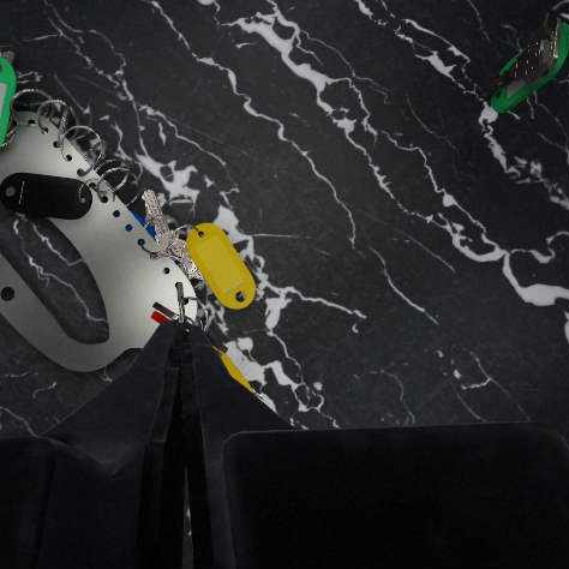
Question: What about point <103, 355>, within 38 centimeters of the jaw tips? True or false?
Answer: true

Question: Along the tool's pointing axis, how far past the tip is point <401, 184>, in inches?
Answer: 6.2 inches

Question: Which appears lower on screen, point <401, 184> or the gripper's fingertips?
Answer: the gripper's fingertips

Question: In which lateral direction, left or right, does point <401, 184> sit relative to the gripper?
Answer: right

